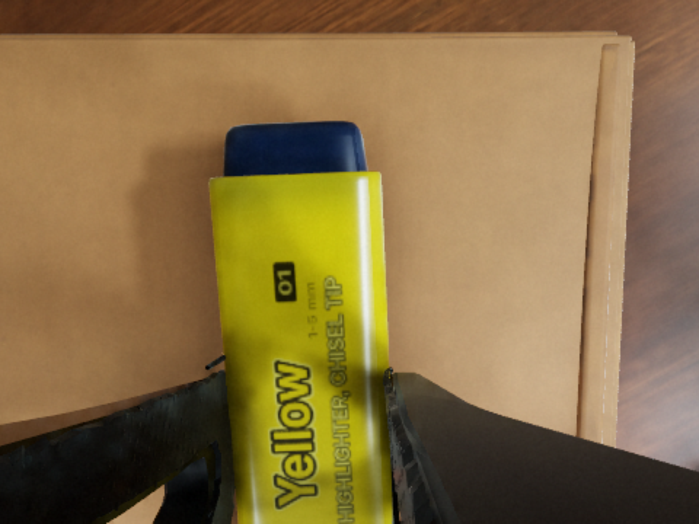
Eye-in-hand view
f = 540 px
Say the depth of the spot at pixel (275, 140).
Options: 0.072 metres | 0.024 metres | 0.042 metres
0.072 metres

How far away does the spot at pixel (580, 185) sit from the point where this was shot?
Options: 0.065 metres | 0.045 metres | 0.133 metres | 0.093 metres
0.093 metres

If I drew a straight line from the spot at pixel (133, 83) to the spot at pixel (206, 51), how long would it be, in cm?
1.5 centimetres

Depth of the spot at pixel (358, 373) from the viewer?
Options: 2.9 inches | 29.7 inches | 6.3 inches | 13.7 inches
2.9 inches

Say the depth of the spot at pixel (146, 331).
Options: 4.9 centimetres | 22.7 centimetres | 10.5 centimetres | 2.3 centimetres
10.5 centimetres

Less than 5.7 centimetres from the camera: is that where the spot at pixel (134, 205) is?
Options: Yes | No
No

